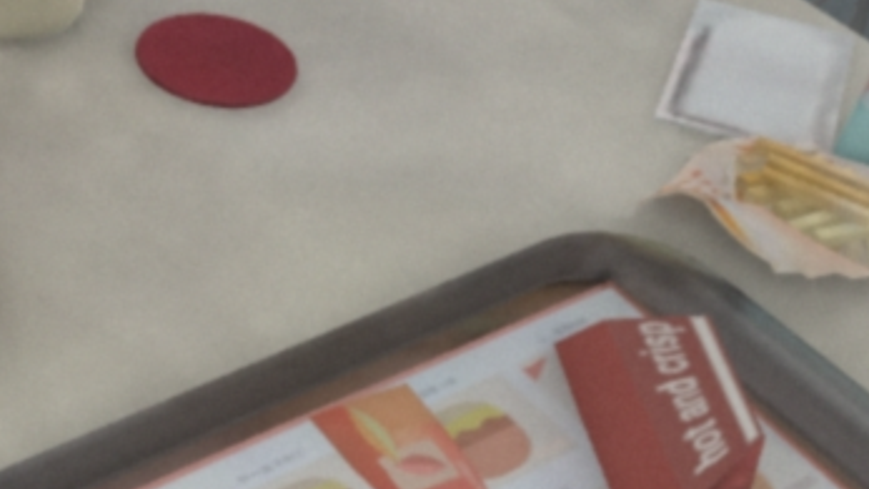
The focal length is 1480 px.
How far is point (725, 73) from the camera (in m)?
0.912
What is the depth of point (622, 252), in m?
0.731
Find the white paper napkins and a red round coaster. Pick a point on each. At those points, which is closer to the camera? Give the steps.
White paper napkins: pixel (802, 84), depth ≈ 92.0 cm
Red round coaster: pixel (196, 63), depth ≈ 81.1 cm
Comparison: 81.1 < 92.0
Closer: red round coaster
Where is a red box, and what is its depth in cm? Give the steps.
Position in the image: (659, 415)
Opposite edges: (593, 451), (743, 390)
Span in the image = sqrt((743 - 593)^2 + (451 - 390)^2) = 162 px
Physical span ≈ 6.9 cm
Distance from the camera = focal length * physical span / span in the image = 1480 * 6.9 / 162 = 63.0 cm
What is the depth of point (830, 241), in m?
0.752
